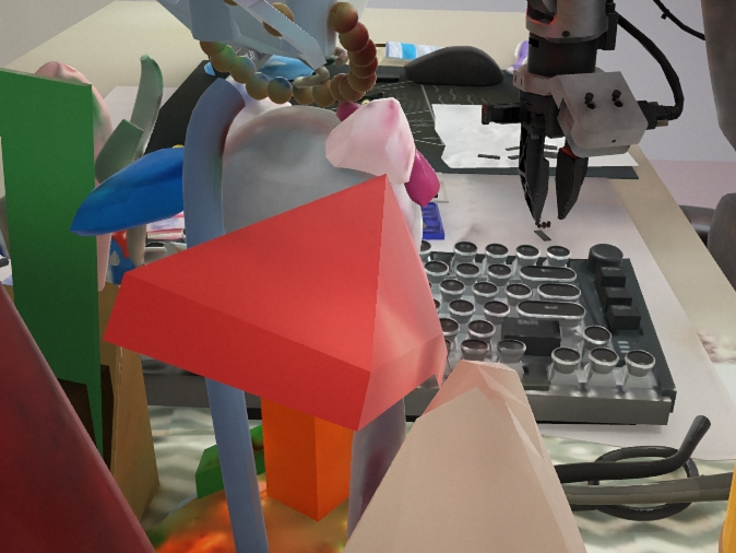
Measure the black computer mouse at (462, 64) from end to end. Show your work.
Real size ≈ 11.0 cm
Endpoints: (407, 64), (496, 64)
Size in pixels = 496 − 407 = 89 px
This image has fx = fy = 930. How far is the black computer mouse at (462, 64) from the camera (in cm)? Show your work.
Distance from the camera = focal length × real size ÷ size in pixels = 930 × 11.0 ÷ 89 = 114.9 cm
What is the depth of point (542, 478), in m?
0.24
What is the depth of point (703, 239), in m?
0.94
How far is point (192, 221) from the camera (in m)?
0.31
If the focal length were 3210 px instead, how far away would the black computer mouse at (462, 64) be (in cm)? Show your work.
Distance from the camera = focal length × real size ÷ size in pixels = 3210 × 11.0 ÷ 89 = 396.7 cm
